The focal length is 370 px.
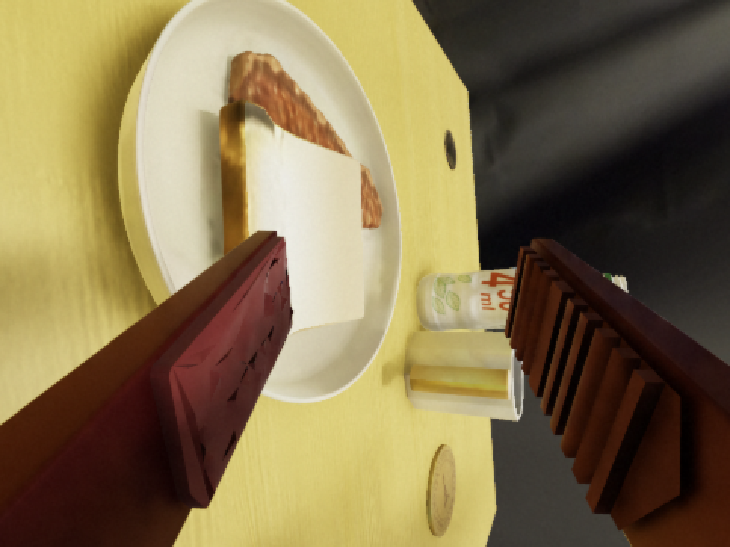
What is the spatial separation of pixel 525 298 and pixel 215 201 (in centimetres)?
15.9

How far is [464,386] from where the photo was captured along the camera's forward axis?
0.962ft

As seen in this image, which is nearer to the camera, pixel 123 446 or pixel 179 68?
pixel 123 446

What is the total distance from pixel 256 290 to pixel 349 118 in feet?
0.81

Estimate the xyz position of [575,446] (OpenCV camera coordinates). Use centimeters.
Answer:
(2.9, 2.4, 4.9)

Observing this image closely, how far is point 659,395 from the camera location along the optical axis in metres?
0.04

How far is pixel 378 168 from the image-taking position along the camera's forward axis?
0.968ft

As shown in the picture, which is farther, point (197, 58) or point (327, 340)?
point (327, 340)

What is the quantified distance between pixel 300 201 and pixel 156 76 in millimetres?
78

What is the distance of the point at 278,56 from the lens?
0.736 feet

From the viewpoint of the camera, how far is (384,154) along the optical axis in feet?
0.95

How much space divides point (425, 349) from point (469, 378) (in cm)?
7.6

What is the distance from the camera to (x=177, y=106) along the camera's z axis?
171mm

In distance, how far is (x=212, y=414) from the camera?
0.148 feet

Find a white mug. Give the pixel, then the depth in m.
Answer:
(493, 378), 0.285 m

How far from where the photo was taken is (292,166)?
0.639ft

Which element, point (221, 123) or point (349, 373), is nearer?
point (221, 123)

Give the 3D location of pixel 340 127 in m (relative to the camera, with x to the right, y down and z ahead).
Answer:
(-0.017, -0.107, 0.278)

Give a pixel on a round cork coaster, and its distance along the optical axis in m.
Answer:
(443, 506), 0.430 m
